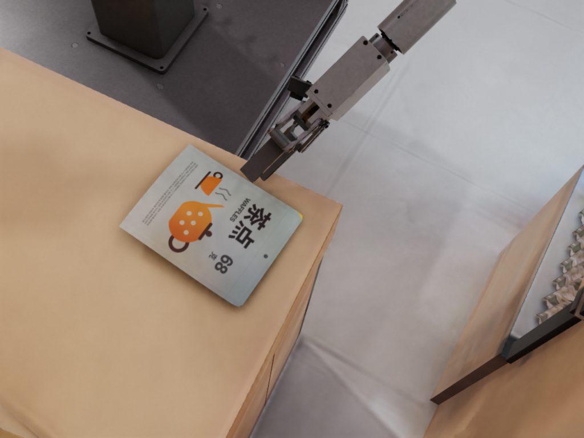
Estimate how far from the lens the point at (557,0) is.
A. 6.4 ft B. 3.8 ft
A.
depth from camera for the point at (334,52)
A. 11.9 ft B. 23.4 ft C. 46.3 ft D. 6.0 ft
D.
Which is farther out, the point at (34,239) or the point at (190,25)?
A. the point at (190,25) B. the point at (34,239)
A.
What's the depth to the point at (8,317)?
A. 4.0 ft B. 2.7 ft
B.
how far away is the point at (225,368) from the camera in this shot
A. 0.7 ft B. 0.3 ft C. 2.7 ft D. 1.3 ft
C.
